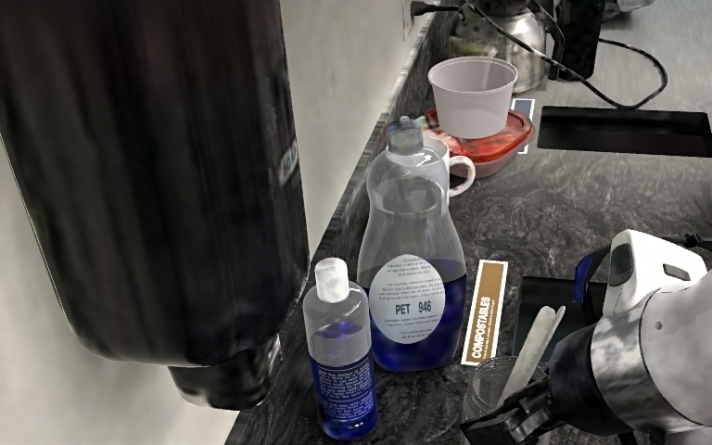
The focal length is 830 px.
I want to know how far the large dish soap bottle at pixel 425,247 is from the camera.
Approximately 75.1 cm.
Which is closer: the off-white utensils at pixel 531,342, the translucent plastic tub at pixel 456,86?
The off-white utensils.
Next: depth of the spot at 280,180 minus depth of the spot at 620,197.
Approximately -71.2 cm.
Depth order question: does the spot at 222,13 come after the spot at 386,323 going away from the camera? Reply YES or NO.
NO.
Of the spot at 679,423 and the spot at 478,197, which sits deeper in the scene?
The spot at 478,197.
